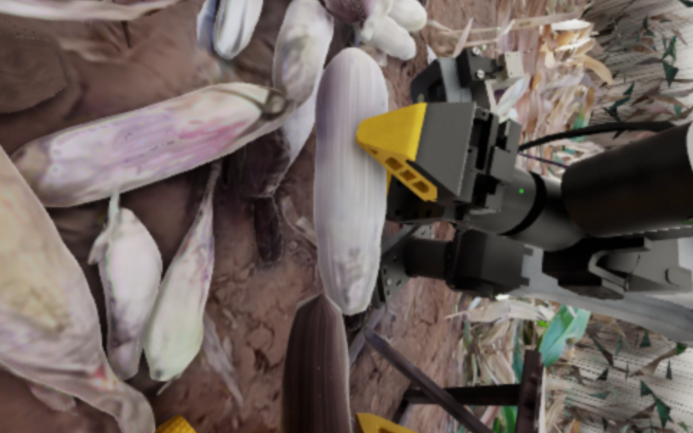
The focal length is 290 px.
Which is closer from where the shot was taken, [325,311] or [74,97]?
[325,311]

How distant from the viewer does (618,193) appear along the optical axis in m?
0.198

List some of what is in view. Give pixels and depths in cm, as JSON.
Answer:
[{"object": "white unshucked corn ear", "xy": [357, 194], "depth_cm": 18.6}, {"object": "small white corn ear", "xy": [121, 245], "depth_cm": 18.4}, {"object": "dark brown strip", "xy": [324, 350], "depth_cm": 6.2}, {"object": "purple streaked corn ear", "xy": [191, 117], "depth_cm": 20.9}]

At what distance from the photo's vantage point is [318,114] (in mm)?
201

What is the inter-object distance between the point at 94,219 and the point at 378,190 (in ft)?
0.698

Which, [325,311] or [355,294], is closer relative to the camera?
[325,311]

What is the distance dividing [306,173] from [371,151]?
20.5 cm

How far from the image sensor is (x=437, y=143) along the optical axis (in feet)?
0.576

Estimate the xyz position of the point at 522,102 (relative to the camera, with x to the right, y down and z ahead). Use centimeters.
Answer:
(69.1, -46.1, 131.7)

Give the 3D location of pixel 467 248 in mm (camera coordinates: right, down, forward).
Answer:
(152, 44, 409)

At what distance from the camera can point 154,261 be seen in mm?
205

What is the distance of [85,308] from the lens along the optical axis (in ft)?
0.537

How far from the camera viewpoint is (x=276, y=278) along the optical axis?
14.08 inches

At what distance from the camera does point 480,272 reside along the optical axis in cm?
38.7

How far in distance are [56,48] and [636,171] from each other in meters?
0.366

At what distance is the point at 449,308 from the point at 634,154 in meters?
0.764

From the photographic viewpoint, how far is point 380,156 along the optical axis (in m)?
0.182

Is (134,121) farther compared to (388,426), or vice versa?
(134,121)
